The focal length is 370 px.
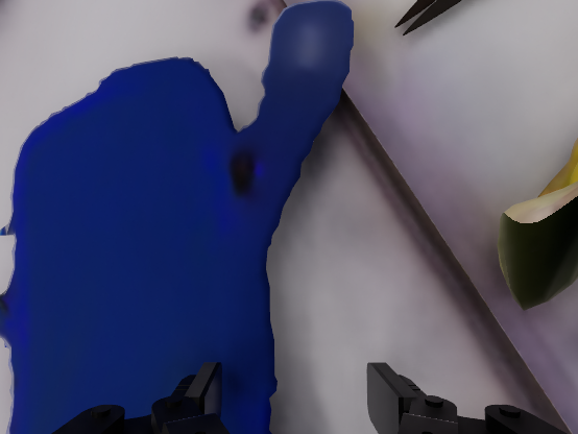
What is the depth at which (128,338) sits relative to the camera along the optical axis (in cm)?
18.2

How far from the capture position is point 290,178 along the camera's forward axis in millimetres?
162

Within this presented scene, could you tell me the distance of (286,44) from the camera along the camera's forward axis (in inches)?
6.62

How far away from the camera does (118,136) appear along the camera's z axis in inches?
7.74

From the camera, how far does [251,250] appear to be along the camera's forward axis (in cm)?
16.3

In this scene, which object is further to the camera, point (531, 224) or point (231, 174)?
point (231, 174)

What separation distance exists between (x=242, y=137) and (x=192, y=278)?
0.226 ft

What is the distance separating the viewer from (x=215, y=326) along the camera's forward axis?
165mm

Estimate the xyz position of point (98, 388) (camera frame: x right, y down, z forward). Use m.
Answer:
(-0.097, 0.087, 0.187)

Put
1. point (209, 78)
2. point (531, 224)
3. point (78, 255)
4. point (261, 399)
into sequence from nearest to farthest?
point (531, 224) < point (261, 399) < point (209, 78) < point (78, 255)

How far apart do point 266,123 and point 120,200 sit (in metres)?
0.09

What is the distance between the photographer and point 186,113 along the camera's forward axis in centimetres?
18.1

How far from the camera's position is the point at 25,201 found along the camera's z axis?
0.725 ft

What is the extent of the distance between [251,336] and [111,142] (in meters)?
0.13

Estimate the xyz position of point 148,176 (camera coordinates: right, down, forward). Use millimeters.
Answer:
(-72, -21, 186)

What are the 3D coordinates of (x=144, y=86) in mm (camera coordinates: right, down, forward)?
(-77, -69, 193)

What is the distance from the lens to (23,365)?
21.1cm

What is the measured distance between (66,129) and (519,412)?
0.24 m

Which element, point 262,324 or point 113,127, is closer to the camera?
point 262,324

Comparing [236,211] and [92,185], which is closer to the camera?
[236,211]

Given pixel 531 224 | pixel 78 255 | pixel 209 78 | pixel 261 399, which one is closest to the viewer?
pixel 531 224

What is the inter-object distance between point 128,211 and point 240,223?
6.6 centimetres
